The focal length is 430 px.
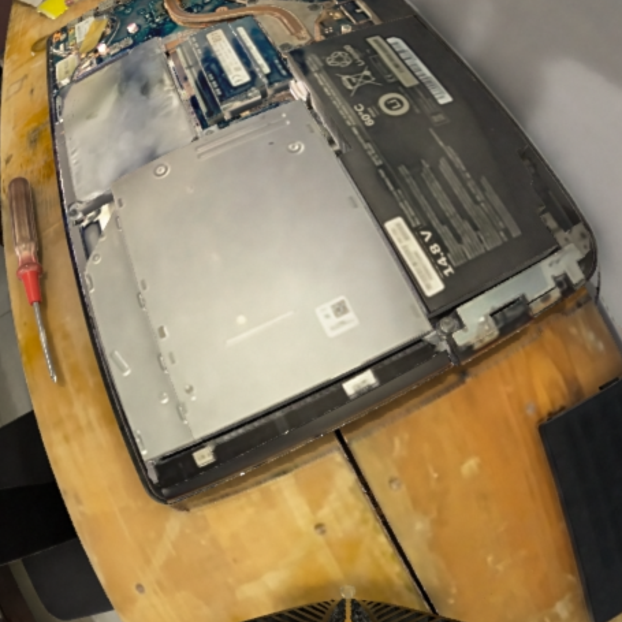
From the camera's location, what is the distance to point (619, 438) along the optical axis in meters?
0.155

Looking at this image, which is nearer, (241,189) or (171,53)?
(241,189)

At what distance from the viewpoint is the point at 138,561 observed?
0.165m

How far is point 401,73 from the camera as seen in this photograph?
19.2 centimetres

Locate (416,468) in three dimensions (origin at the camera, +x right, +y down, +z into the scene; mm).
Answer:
(43, 66, 169)

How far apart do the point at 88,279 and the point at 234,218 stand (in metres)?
0.074

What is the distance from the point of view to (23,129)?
233mm

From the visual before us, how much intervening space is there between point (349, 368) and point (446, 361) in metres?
0.037

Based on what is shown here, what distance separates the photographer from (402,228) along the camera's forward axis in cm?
17.1

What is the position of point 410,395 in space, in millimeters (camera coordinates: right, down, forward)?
(42, 36, 177)

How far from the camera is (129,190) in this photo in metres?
0.184

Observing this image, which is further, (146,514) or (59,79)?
(59,79)

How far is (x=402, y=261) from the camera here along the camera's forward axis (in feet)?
0.550

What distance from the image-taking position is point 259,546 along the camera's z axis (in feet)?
0.541

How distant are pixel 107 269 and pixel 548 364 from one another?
0.674 feet

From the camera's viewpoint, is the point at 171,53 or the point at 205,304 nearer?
the point at 205,304

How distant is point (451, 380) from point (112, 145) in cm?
20.3
